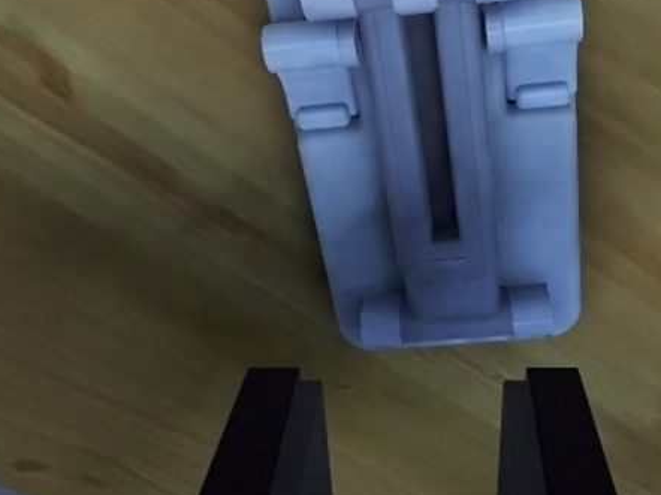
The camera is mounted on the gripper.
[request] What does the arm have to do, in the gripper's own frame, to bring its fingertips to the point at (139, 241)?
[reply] 7.7 centimetres to the left, then 2.8 centimetres down, then 9.4 centimetres forward.
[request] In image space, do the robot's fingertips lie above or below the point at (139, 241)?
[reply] Below.
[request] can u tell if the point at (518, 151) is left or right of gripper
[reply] Right.
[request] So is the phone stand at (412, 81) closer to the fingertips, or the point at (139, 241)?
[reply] The phone stand.
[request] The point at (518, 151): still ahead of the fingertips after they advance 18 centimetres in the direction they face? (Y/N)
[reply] N.
